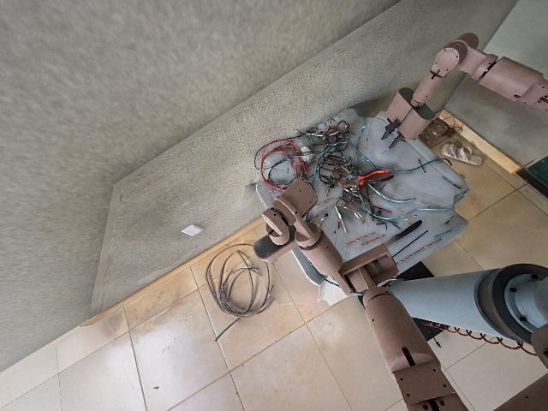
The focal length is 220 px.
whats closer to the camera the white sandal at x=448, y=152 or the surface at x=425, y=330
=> The surface at x=425, y=330
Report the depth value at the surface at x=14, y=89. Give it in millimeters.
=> Approximately 441 millimetres
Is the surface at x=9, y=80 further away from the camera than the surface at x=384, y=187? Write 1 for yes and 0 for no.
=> 0
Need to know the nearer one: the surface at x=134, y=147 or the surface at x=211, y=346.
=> The surface at x=134, y=147
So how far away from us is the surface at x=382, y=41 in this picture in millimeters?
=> Approximately 827 millimetres
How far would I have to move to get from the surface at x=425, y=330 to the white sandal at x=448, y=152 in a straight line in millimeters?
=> Approximately 1188 millimetres
